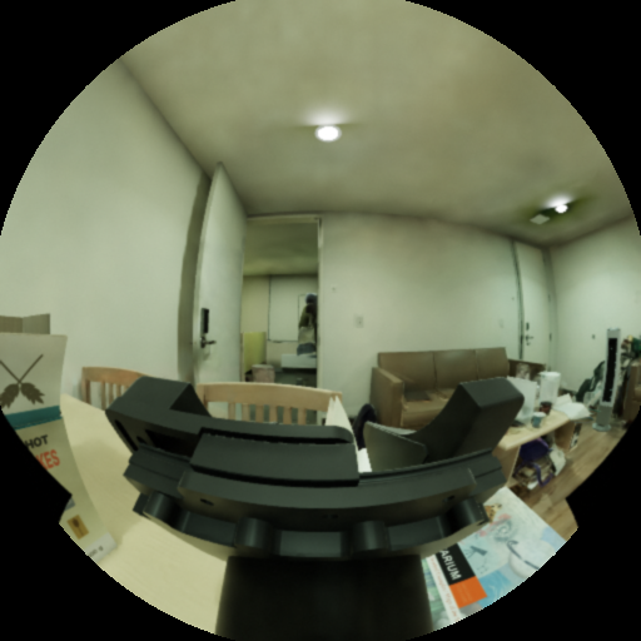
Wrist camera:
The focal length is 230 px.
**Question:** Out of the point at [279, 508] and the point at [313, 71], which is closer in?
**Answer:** the point at [279, 508]

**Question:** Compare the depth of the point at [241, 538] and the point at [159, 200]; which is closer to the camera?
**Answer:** the point at [241, 538]

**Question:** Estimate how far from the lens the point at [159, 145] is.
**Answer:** 92.0 cm

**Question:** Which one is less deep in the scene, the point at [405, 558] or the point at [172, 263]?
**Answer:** the point at [405, 558]

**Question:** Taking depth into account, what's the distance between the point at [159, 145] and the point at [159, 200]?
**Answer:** 40.5 cm

